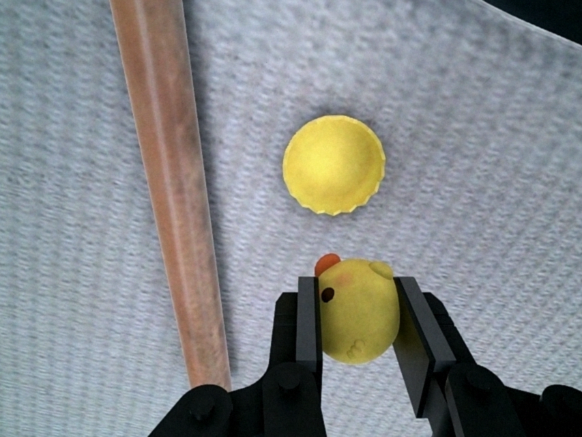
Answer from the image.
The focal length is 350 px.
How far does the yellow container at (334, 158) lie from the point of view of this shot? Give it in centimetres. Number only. 17.6
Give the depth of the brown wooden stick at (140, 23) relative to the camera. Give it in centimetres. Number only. 12.9
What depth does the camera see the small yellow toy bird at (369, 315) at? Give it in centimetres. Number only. 10.2
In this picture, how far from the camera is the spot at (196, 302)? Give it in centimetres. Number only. 18.8
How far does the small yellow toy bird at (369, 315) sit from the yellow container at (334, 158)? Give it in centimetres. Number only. 9.3
